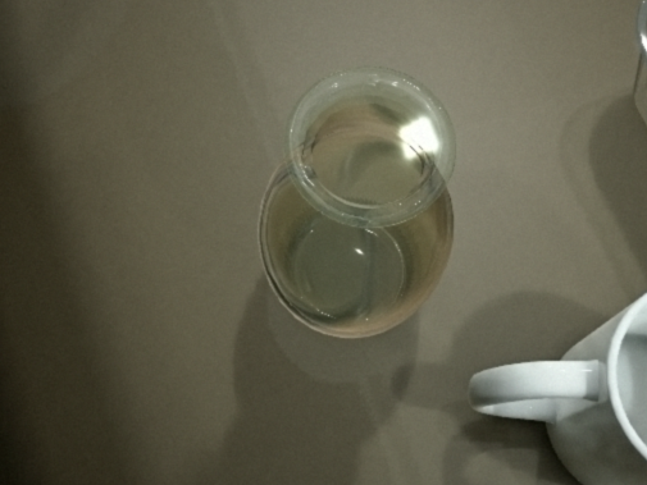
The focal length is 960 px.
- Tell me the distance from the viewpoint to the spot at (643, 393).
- 17.6 inches.
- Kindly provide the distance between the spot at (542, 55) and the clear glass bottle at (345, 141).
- 6.1 inches.
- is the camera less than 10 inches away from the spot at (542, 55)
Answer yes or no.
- No.
